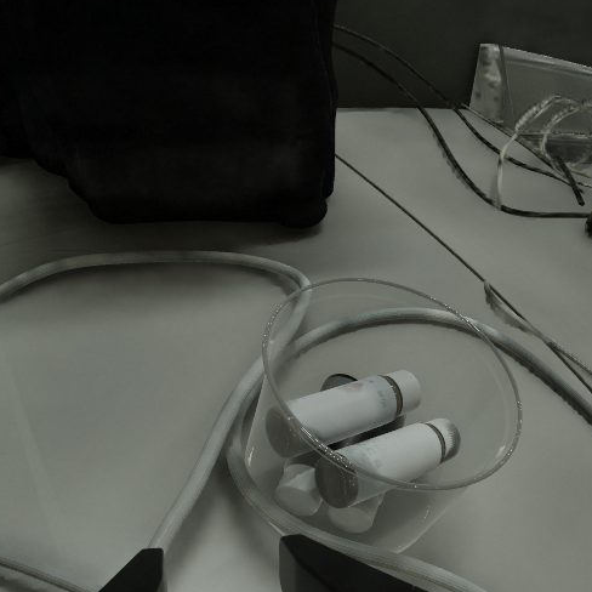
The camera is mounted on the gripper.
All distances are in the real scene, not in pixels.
The distance of point (339, 426) from point (349, 94) is about 555 millimetres.
The distance from the camera to point (22, 568) is 182 millimetres.
The camera sees point (339, 426) at a depth of 246 millimetres.
The camera depth at point (349, 94) is 703 millimetres.
The camera depth at point (409, 383) is 274 millimetres.
The distance from the camera to point (217, 45) comes out to 332 millimetres.
From the viewpoint of this photo, point (272, 40) is 342 millimetres away.
Point (529, 360) has a depth from the camera of 379 millimetres.
